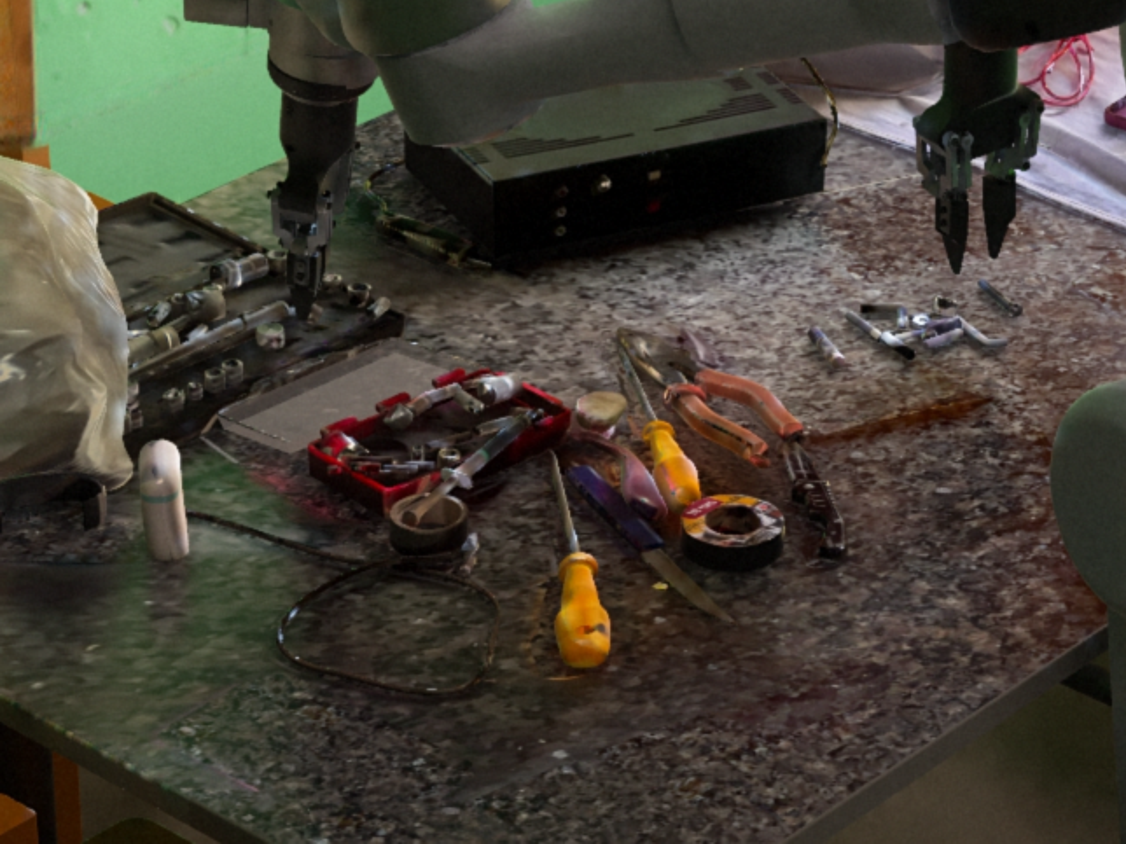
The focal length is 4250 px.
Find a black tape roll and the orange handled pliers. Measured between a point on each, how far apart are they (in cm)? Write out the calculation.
Black tape roll: pixel (695, 547), depth ≈ 262.2 cm
Orange handled pliers: pixel (651, 357), depth ≈ 283.3 cm
Difference in the image plane ≈ 12.3 cm
Depth difference = 283.3 - 262.2 = 21.1 cm
Total distance = sqrt(difference in the image plane^2 + depth difference^2) = sqrt(12.3^2 + 21.1^2) = 24.4 cm
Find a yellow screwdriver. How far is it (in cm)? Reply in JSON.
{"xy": [674, 481], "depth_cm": 267.3}
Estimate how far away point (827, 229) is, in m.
3.044
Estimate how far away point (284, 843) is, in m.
2.348
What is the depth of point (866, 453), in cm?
276.0
